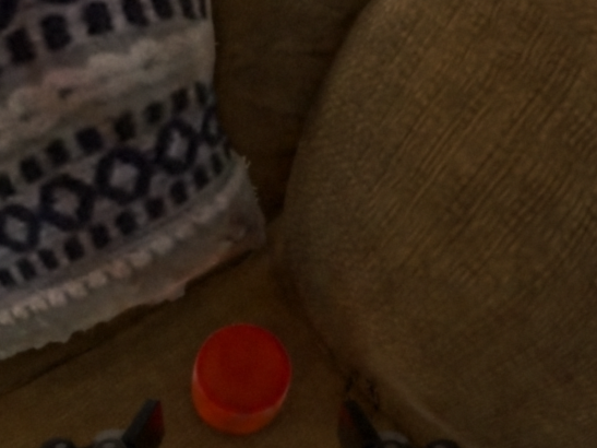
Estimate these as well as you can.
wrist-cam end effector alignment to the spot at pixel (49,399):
204mm to the left / 67mm down
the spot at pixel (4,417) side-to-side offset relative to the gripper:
265mm to the left
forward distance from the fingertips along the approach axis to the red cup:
27mm
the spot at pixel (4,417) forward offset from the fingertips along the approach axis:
67mm
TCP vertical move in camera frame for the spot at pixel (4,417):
down
